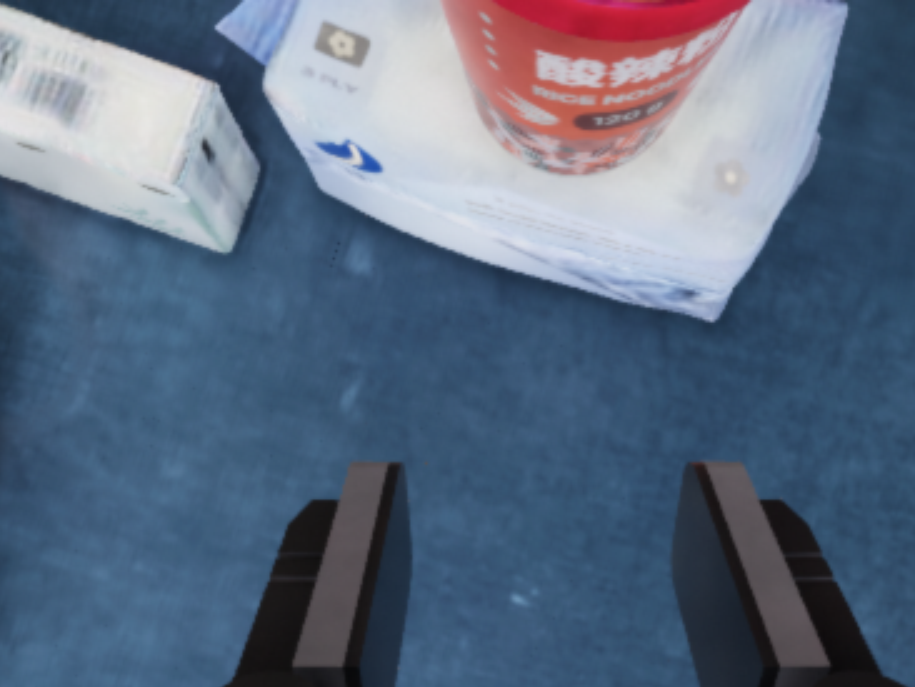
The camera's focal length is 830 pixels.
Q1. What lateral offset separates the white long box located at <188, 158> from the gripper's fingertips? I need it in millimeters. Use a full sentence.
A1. Taken left-right from the claw, the white long box located at <188, 158> is located 129 millimeters left.

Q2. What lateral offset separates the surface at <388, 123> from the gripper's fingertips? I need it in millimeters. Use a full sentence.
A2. Taken left-right from the claw, the surface at <388, 123> is located 48 millimeters left.

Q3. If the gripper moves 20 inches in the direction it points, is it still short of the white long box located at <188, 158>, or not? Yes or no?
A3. no

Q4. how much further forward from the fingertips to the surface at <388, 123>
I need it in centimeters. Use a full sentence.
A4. Along the tool axis, the surface at <388, 123> sits beyond the tool tip by 23.8 centimeters.

